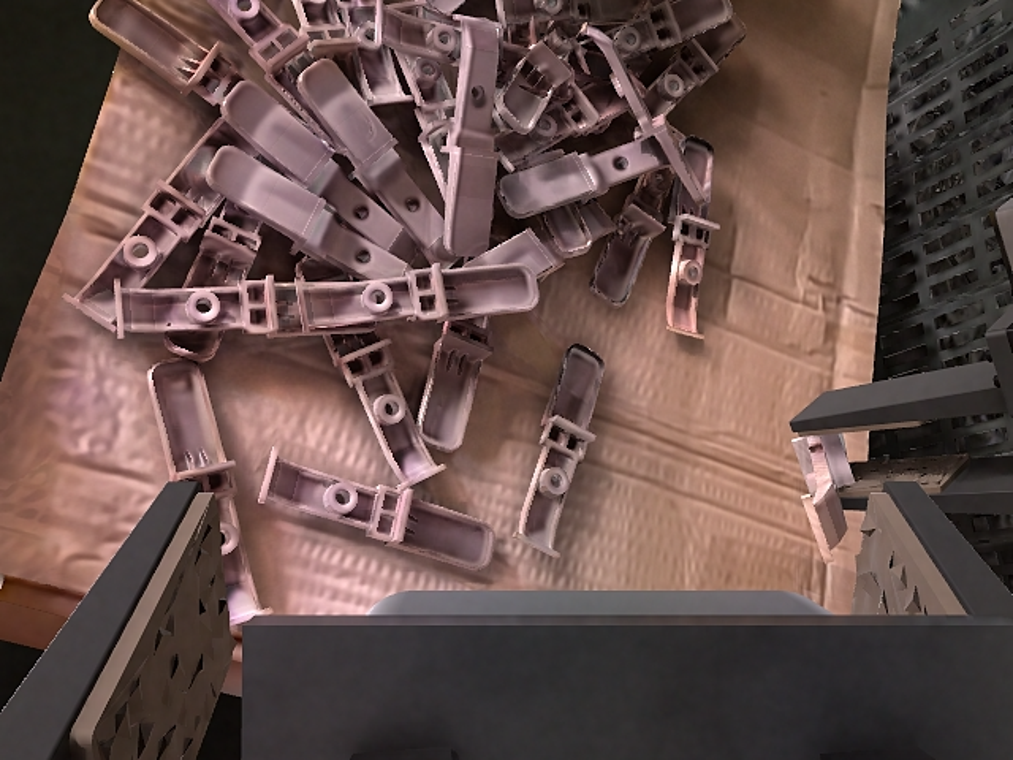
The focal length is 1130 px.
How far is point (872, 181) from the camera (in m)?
0.636
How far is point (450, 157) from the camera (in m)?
0.474
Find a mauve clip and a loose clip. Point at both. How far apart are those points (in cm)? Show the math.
Mauve clip: at (820, 463), depth ≈ 36.3 cm
Loose clip: at (421, 528), depth ≈ 45.1 cm
Gap across the image ≈ 13.9 cm
Depth gap = 45.1 - 36.3 = 8.8 cm
Total distance = √(gap across the image² + depth gap²) = √(13.9² + 8.8²) = 16.5 cm
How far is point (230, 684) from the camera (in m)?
0.648
